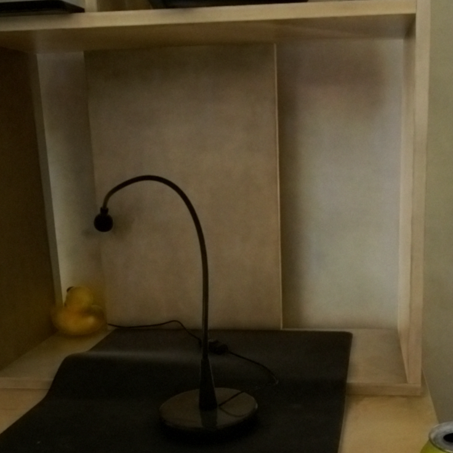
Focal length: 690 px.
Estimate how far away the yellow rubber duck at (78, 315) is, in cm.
111.6
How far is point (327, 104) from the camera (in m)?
1.102
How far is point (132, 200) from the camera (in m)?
1.119
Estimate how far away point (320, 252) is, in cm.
116.4
